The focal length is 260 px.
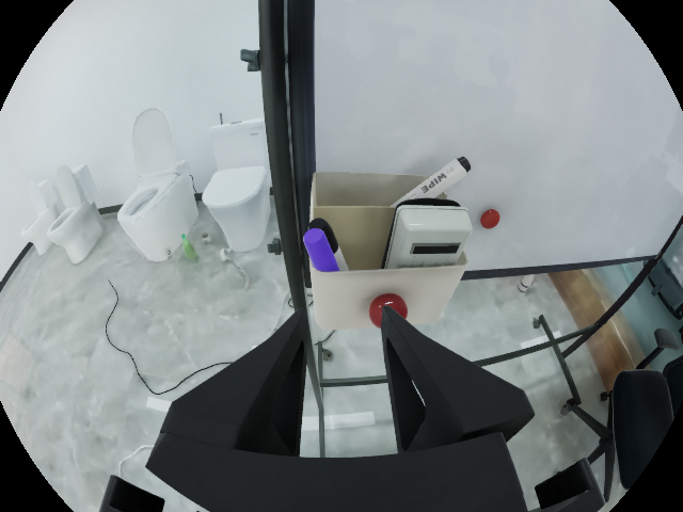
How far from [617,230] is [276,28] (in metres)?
0.654

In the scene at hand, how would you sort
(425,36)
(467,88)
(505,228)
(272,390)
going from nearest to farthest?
(272,390) < (425,36) < (467,88) < (505,228)

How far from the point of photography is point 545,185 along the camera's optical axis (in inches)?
9.53

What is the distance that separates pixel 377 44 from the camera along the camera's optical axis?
5.92 inches

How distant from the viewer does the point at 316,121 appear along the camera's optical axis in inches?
7.70

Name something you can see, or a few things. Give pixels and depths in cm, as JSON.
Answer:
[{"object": "black swivel chair", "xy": [568, 408], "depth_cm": 74.3}, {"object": "white marker pen", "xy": [460, 163], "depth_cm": 18.9}, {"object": "dark metal board stand", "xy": [278, 59], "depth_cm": 14.7}]

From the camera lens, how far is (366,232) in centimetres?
21.4

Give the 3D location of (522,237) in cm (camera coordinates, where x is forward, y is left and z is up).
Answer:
(30.3, -26.0, 2.7)

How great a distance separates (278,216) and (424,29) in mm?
220

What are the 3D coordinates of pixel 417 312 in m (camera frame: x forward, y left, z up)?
(0.216, -0.068, -0.050)

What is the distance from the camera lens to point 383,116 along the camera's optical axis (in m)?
0.195

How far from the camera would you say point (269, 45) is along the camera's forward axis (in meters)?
0.138

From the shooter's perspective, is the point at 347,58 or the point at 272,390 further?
the point at 347,58

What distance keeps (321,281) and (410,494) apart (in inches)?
6.15

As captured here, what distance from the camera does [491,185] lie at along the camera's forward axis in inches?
9.64

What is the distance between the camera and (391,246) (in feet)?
0.640

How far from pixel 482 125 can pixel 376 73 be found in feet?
0.375

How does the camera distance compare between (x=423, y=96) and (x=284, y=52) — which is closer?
(x=284, y=52)
